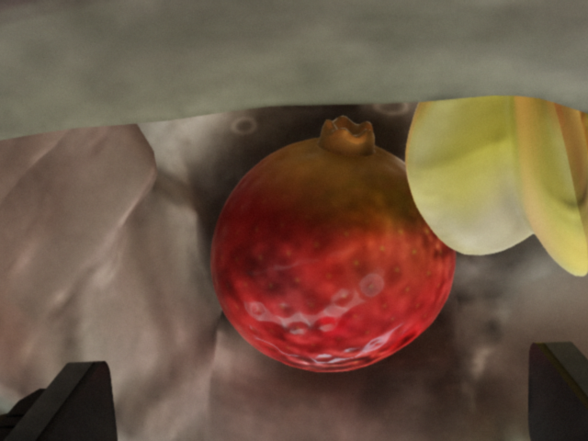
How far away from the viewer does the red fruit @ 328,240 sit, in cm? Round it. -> Roughly 20 centimeters from the viewpoint.
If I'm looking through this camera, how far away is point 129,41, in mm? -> I'd estimate 63 millimeters.
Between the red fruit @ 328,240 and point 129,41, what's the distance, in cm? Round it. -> My estimate is 14 centimeters.
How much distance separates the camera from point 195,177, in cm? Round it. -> 24 centimeters, roughly.
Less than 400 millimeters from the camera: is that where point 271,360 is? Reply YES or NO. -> YES
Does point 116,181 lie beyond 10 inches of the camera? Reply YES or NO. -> NO
